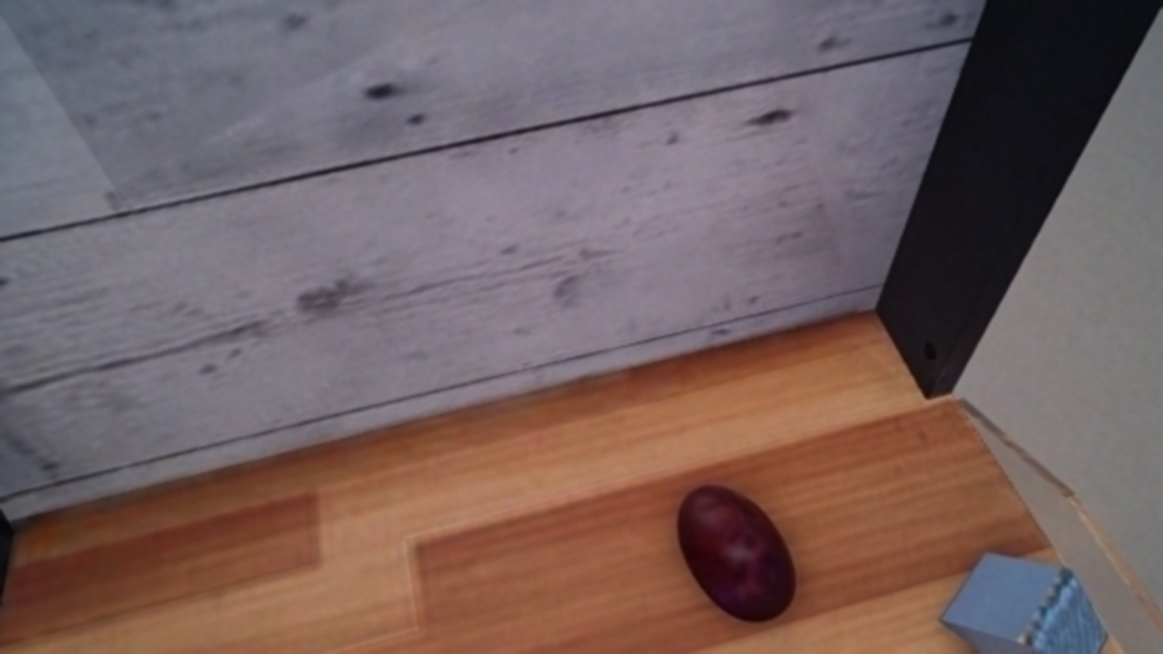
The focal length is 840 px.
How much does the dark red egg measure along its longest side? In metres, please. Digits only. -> 0.047
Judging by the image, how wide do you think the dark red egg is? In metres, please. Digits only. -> 0.031
